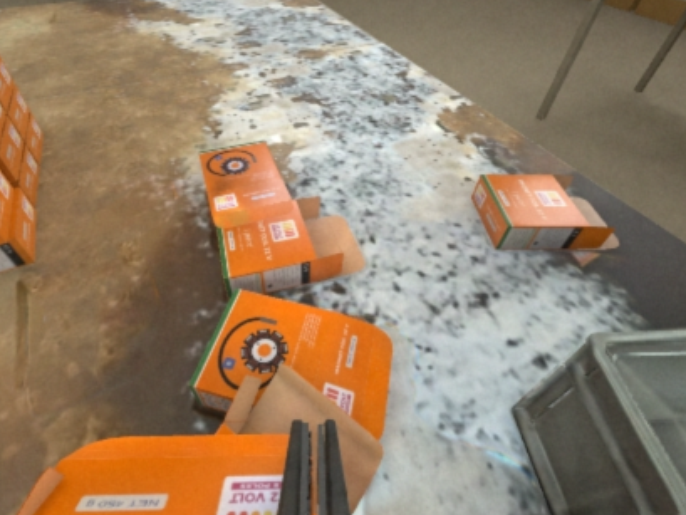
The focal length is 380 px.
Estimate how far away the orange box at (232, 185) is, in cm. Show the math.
Real size ≈ 10.3 cm
Opposite edges: (206, 191), (279, 175)
Size in the image = √((279 − 206)² + (191 − 175)²) = 75 px
Depth = focal length × real size ÷ size in the image = 380 × 10.3 ÷ 75 = 52.2 cm
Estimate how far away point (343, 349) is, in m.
0.36
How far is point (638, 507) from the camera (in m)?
0.22
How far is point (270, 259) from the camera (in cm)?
42.9
